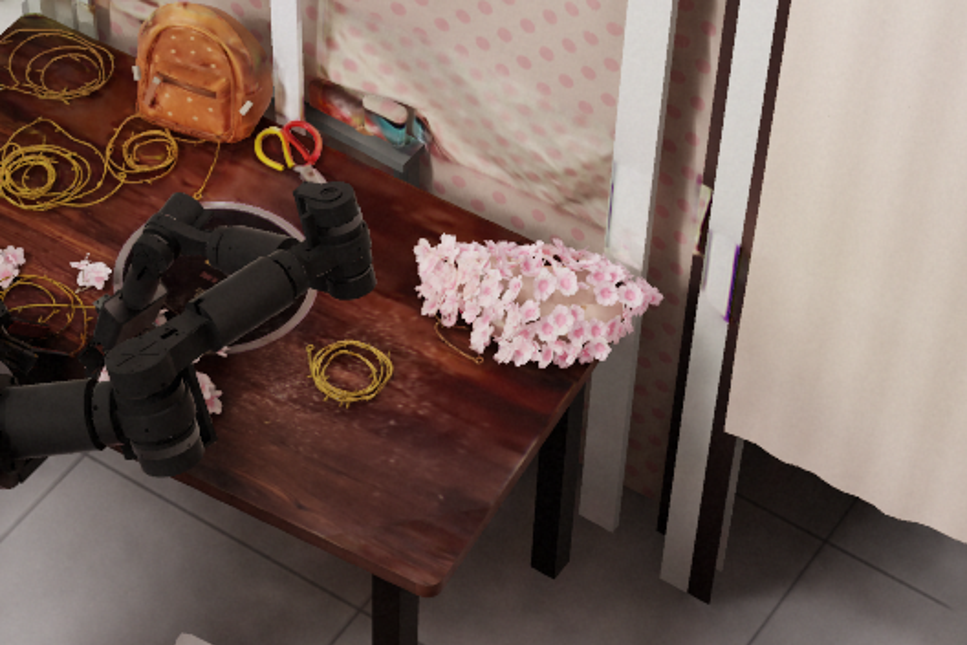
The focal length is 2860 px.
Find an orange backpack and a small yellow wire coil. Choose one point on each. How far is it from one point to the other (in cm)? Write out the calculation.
Orange backpack: at (206, 98), depth: about 453.7 cm
Small yellow wire coil: at (330, 394), depth: about 431.9 cm
Offset in the image plane: about 53.1 cm
Depth offset = 453.7 - 431.9 = 21.8 cm
Straight-line distance = sqrt(offset in the image plane^2 + depth offset^2) = sqrt(53.1^2 + 21.8^2) = 57.4 cm
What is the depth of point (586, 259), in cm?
451.2
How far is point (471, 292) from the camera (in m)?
4.34
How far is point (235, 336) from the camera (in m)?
3.67
